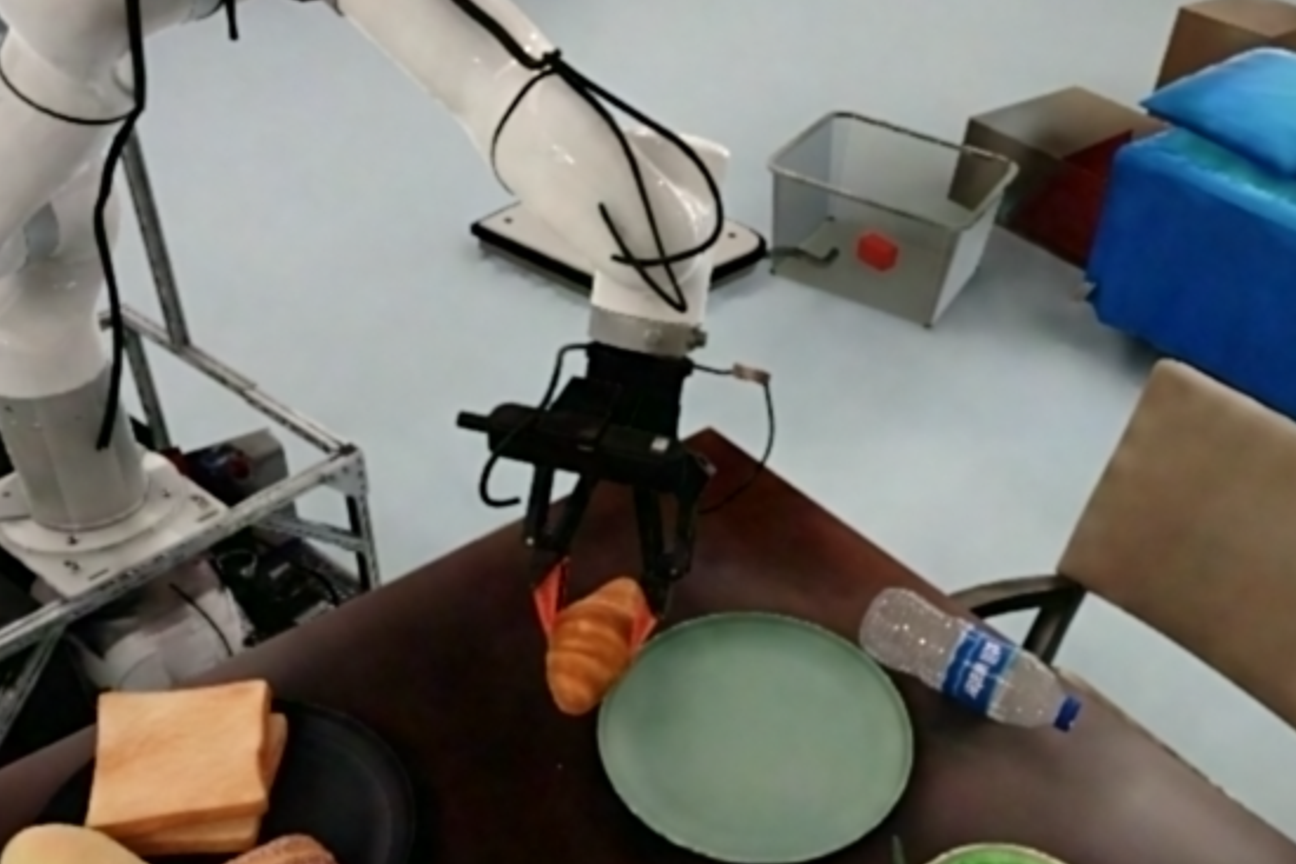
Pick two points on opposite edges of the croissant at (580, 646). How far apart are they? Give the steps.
Real size ≈ 6.3 cm
Edge pixels: (549, 645), (628, 648)
Size in pixels = √((628 − 549)² + (648 − 645)²) = 79 px
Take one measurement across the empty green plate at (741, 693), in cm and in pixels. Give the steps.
Real size ≈ 26.1 cm
Edge pixels: (598, 739), (911, 739)
Size in pixels = 911 − 598 = 313 px
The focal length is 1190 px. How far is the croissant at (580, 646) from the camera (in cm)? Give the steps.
Depth = focal length × real size ÷ size in pixels = 1190 × 6.3 ÷ 79 = 94.9 cm
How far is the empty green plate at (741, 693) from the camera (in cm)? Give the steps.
Depth = focal length × real size ÷ size in pixels = 1190 × 26.1 ÷ 313 = 99.2 cm
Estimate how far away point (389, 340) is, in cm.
270.5
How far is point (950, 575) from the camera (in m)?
2.35
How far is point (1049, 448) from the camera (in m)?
2.73
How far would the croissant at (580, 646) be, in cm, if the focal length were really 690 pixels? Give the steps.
Depth = focal length × real size ÷ size in pixels = 690 × 6.3 ÷ 79 = 55.0 cm
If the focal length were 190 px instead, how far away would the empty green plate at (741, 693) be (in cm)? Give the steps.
Depth = focal length × real size ÷ size in pixels = 190 × 26.1 ÷ 313 = 15.8 cm
